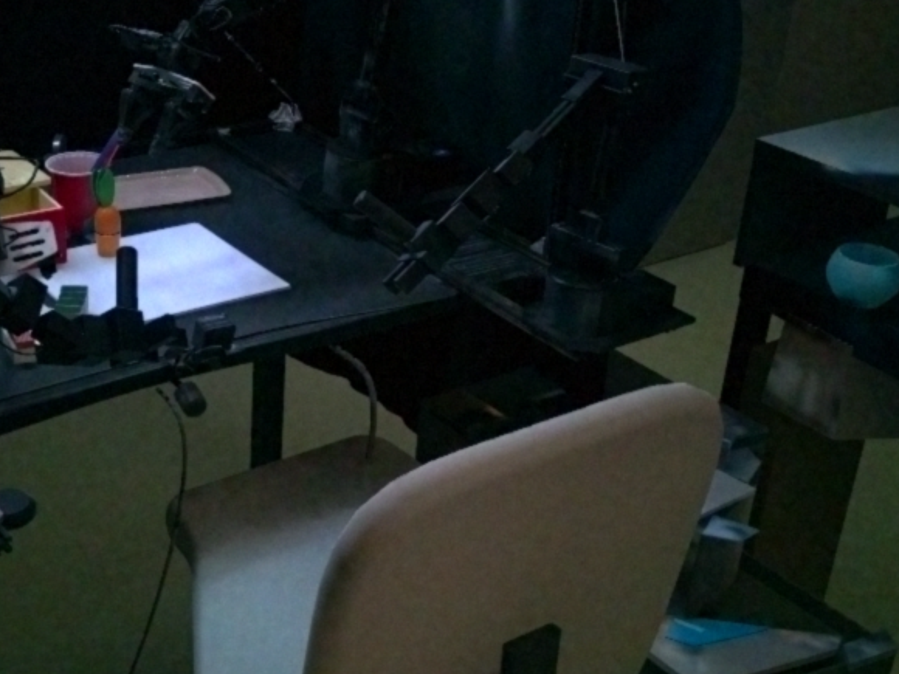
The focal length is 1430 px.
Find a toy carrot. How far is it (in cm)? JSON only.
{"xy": [106, 225], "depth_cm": 214.1}
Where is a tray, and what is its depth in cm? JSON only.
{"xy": [124, 197], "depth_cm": 240.0}
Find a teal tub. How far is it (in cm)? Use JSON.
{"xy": [867, 276], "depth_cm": 210.0}
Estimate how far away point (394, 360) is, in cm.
275.9
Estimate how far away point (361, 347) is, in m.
2.832
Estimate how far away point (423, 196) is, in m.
2.373
